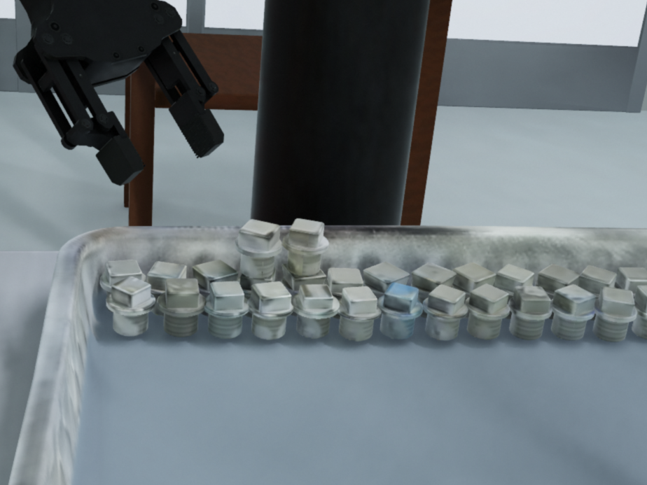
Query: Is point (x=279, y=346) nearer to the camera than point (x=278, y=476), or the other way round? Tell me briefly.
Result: Point (x=278, y=476) is in front.
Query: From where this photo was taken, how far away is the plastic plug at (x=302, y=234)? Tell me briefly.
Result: It's roughly 60.5 centimetres from the lens.
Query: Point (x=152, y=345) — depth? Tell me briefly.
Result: Point (x=152, y=345) sits about 58.8 centimetres away.
